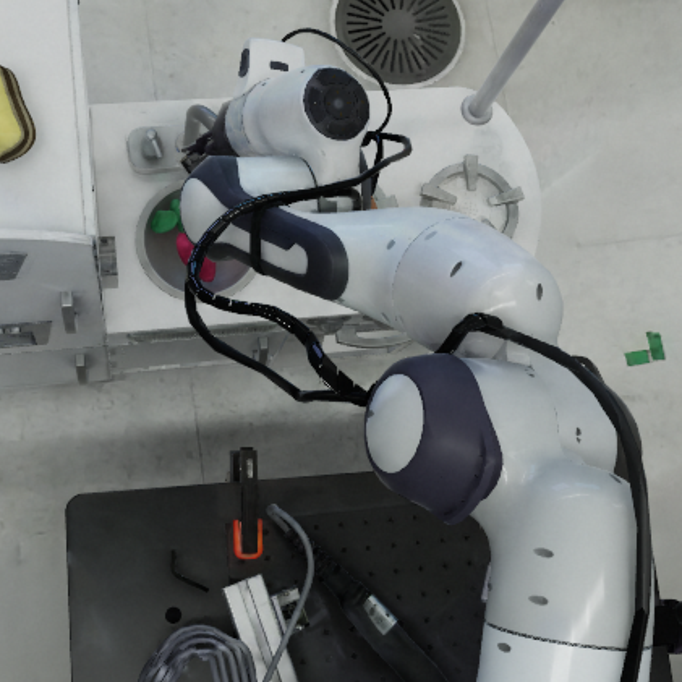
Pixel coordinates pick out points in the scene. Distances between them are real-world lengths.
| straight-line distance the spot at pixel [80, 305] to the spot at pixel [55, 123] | 26 cm |
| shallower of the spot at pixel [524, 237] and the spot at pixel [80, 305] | The spot at pixel [80, 305] |
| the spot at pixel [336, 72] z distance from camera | 113 cm |
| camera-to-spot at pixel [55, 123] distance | 115 cm |
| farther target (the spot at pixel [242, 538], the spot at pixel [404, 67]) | The spot at pixel [404, 67] |
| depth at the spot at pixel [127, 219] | 153 cm |
